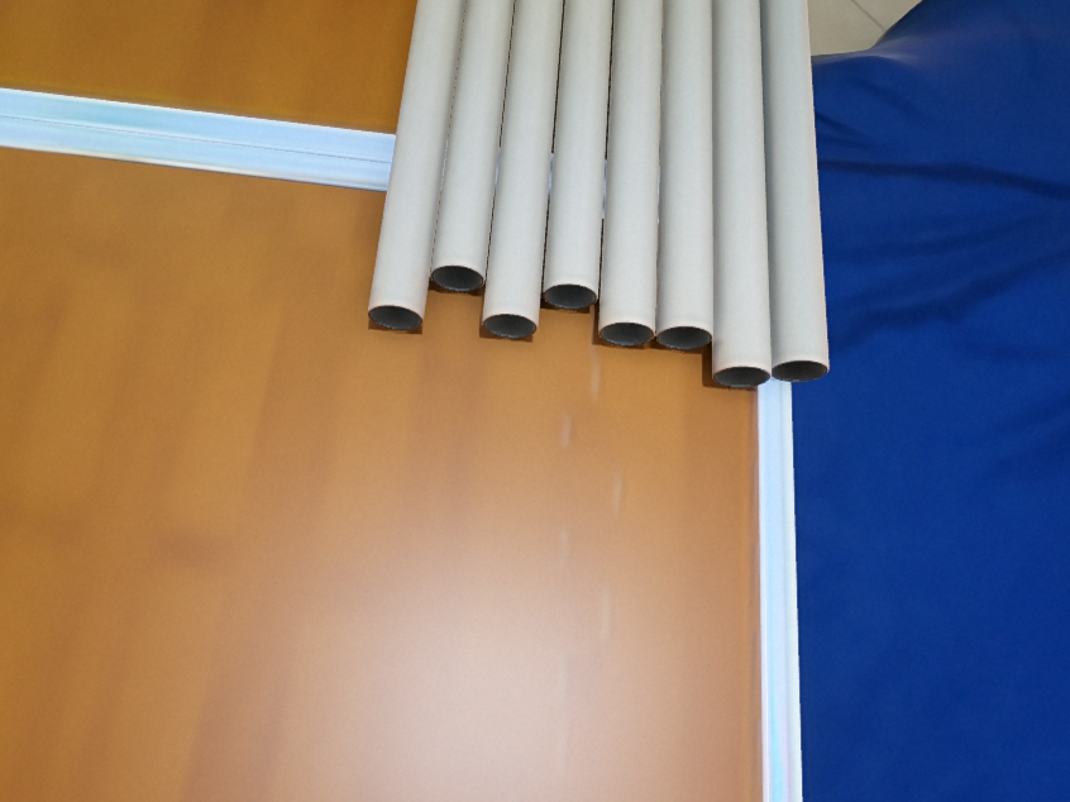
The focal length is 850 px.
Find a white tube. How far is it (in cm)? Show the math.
Position in the image: (582, 268)
Edges: (554, 152), (604, 155)
Size in the image = sqrt((604 - 554)^2 + (155 - 152)^2) = 50 px
True size: about 1.5 cm
Distance = focal length * true size / size in the image = 850 * 1.5 / 50 = 25.5 cm
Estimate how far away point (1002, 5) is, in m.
0.907
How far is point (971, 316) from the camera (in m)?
0.742
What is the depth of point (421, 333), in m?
0.249
